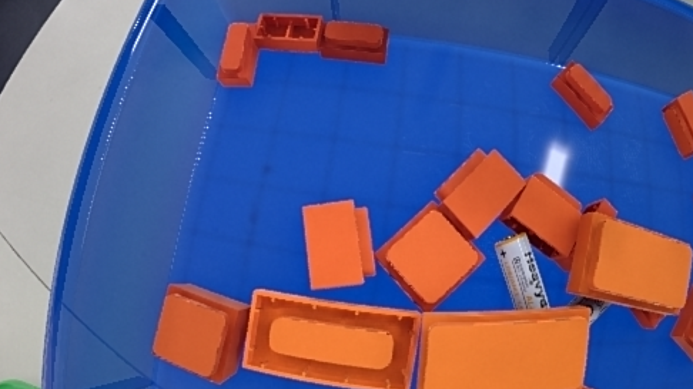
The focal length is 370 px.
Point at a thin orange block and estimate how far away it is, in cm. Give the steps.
Pixel: (367, 37)
Edge pixels: (320, 38), (387, 45)
Apparent size = √((387 - 320)² + (45 - 38)²) = 67 px
Actual size ≈ 3.1 cm
Depth = focal length × actual size / apparent size = 370 × 3.1 / 67 = 17.1 cm
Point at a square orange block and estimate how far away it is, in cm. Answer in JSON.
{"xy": [427, 252], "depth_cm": 12.7}
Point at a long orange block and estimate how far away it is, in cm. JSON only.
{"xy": [643, 284], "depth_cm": 9.5}
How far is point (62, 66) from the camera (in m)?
0.21
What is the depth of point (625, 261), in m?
0.10
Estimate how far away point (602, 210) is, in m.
0.12
